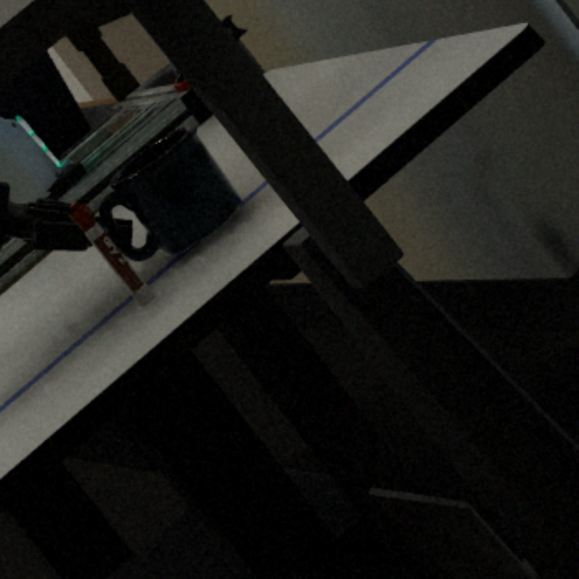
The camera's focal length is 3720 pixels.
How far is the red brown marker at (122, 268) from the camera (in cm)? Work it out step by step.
Actual size ≈ 9.2 cm
Endpoints: (91, 228), (149, 302)
Apparent size = √((149 - 91)² + (302 - 228)²) = 94 px
Depth = focal length × actual size / apparent size = 3720 × 9.2 / 94 = 364.1 cm
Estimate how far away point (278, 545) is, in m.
4.287
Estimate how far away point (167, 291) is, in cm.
359.5
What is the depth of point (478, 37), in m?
3.646
